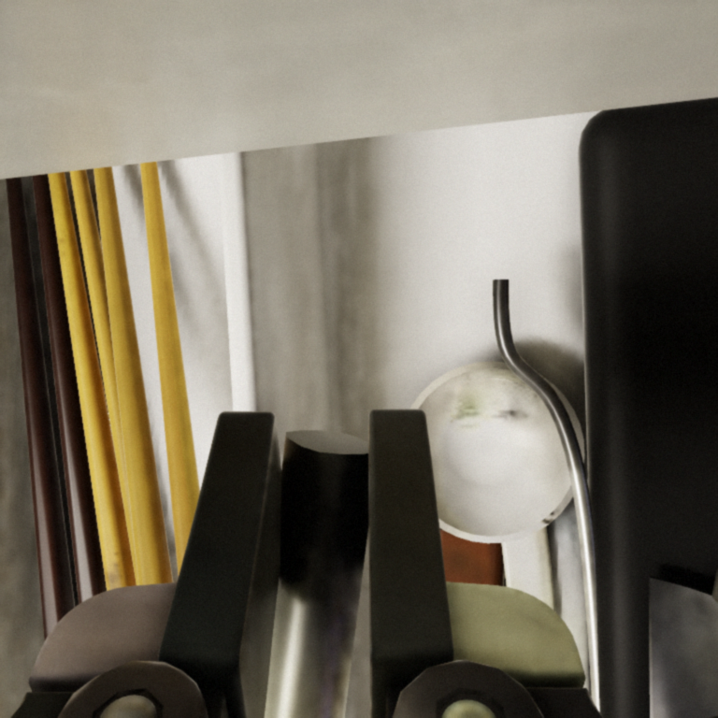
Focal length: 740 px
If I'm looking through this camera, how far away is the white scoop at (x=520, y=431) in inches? 6.5 in
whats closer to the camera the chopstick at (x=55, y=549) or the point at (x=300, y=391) the point at (x=300, y=391)
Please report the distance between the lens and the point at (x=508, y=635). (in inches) 2.7 in
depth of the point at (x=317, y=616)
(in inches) 3.8 in
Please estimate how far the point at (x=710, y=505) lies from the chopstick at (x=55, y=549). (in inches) 6.1 in
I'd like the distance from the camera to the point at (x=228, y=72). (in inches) 1.3 in
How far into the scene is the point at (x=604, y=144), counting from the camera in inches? 5.5 in
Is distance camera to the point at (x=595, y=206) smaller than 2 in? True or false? false
